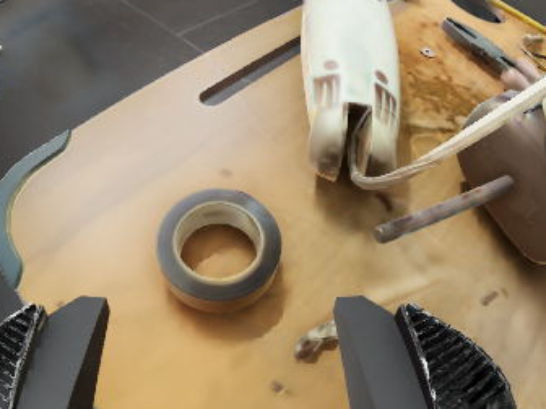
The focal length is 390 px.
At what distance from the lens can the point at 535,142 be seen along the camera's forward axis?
159 millimetres

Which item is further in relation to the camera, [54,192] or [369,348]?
[54,192]

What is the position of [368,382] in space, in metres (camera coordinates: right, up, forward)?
(0.026, -0.047, 0.094)

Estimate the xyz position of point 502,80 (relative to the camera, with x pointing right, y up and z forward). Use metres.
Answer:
(0.203, 0.101, 0.283)

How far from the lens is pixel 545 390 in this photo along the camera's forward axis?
157mm

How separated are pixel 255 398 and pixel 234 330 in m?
0.03

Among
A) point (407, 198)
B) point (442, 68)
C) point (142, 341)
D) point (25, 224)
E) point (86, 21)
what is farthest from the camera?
point (86, 21)

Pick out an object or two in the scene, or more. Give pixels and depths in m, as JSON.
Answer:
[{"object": "white plastic appliance housing", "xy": [342, 104], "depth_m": 0.187}, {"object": "pink handled pliers", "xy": [517, 75], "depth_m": 0.271}, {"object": "tape roll", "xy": [236, 211], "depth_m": 0.180}]

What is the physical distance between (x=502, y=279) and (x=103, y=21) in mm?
1356

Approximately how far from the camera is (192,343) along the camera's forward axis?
159 millimetres

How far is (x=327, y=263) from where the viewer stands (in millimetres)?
187

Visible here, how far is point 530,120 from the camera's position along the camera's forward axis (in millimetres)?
164

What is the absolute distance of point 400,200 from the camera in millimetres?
213

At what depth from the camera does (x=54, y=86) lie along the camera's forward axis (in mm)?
936

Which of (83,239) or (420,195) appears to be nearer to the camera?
(83,239)

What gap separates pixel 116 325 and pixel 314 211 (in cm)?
11.4

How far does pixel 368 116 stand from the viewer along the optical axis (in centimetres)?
19.3

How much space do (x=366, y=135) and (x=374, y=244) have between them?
0.184 feet
